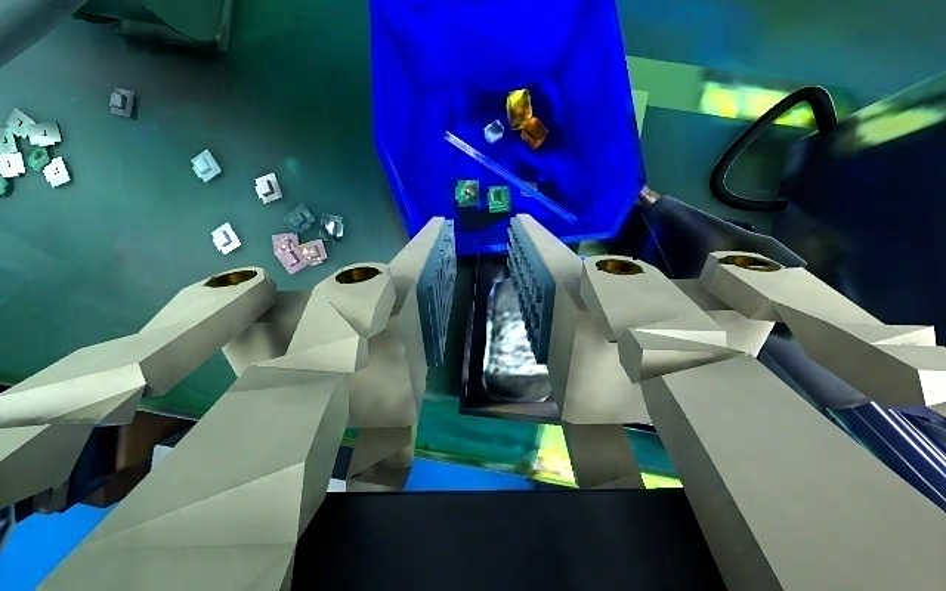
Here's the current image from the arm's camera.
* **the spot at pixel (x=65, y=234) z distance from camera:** 18 cm
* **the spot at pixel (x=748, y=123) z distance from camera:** 17 cm
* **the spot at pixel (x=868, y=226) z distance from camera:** 13 cm
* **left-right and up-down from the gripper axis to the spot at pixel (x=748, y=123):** 16 cm right and 4 cm up
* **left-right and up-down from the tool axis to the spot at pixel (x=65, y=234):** 27 cm left and 2 cm down
